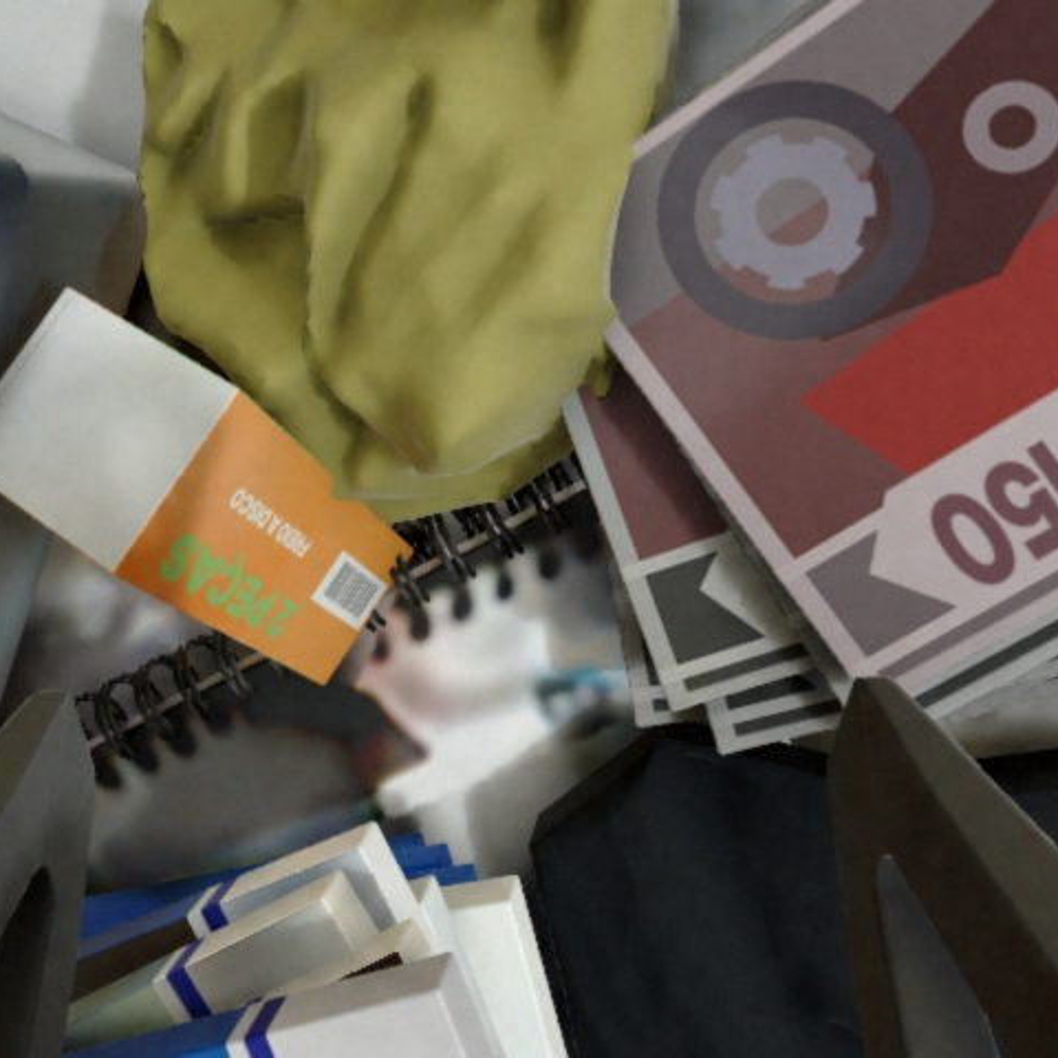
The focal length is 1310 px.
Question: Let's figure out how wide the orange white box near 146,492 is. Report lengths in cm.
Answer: 4.2 cm

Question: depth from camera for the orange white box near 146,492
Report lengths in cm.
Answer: 24.8 cm

